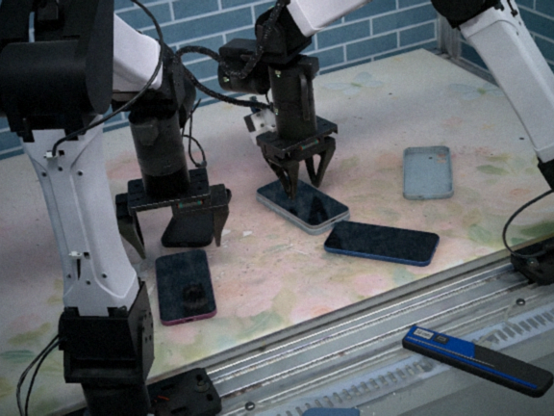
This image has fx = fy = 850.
Which is nearest the camera out of the spot at pixel column 70, row 84 and the spot at pixel column 296, row 131? The spot at pixel column 70, row 84
Checking: how far is the black phone @ column 305, row 211 from my camera right now, in cm? No need to be exact. Approx. 123 cm
Range to the spot at pixel column 334, row 244, in cm? No need to be exact. Approx. 116 cm
i need the depth for the spot at pixel column 23, row 221
I need it in cm. No need to be exact. Approx. 132 cm
Quick check: how far is the black phone @ column 305, row 211 from the spot at pixel column 23, row 221, in cm? No need to be exact. Approx. 44 cm
